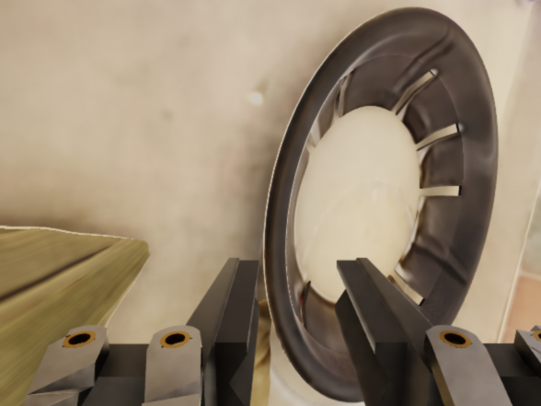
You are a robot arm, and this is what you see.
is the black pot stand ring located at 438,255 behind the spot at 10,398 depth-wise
yes

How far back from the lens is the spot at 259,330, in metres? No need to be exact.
about 0.18 metres

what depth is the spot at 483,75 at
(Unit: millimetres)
about 255 millimetres

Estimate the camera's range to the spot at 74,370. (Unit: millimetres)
about 63 millimetres

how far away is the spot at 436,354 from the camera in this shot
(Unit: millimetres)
about 65 millimetres

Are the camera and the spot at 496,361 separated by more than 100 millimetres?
no

